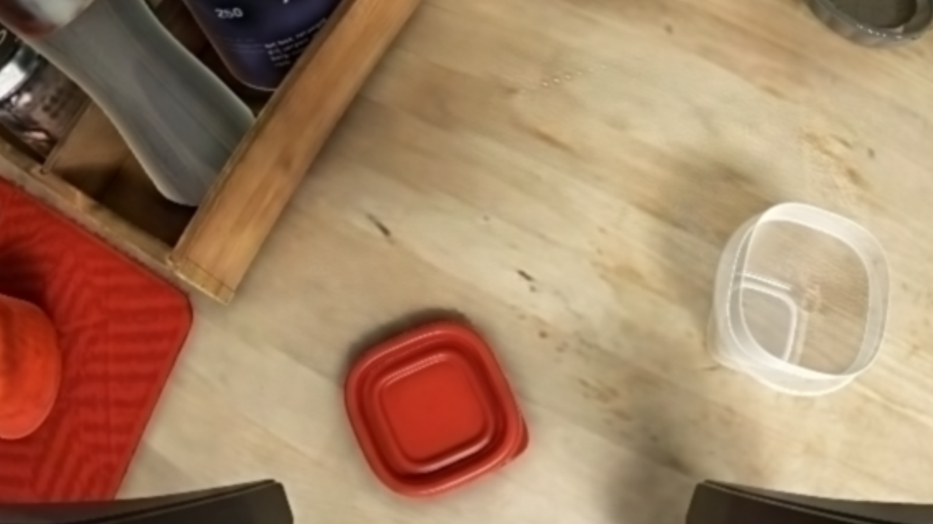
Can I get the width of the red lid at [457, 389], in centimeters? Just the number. 7
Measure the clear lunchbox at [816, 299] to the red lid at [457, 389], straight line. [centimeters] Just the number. 16
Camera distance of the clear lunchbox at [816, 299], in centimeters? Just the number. 26
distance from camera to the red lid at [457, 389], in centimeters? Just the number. 26
